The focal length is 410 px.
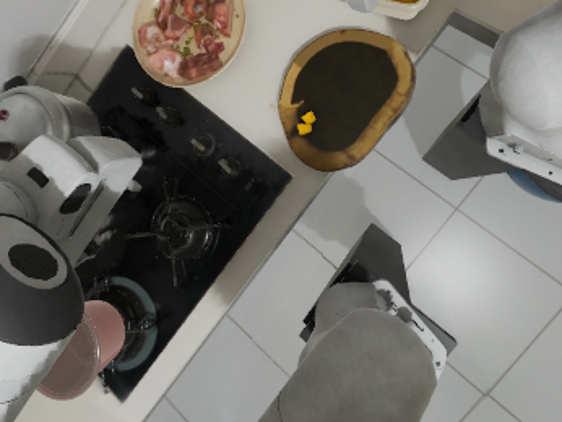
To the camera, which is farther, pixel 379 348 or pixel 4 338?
pixel 379 348

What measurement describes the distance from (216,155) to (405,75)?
0.385 meters

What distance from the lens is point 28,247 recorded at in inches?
10.95

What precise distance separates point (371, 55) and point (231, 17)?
29.9 centimetres

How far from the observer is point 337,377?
36.4 centimetres

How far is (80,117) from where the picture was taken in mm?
739

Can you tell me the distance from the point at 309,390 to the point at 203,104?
59.3 cm

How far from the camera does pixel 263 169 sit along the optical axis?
0.775 m

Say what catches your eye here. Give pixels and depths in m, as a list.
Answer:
- silver pressure cooker (62, 107): 0.702 m
- round board (359, 72): 0.686 m

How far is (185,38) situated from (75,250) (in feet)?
1.750

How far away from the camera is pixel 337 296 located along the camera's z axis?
0.694 metres

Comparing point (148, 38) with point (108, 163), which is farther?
point (148, 38)

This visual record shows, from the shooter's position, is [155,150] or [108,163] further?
[155,150]

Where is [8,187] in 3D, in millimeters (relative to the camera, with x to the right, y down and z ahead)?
(-226, -22, 340)

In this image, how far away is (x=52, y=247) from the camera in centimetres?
29.4

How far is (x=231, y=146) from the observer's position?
79.1 centimetres

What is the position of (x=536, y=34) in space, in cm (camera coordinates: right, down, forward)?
(20.5, -14.3, 30.6)

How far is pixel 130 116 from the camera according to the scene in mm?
849
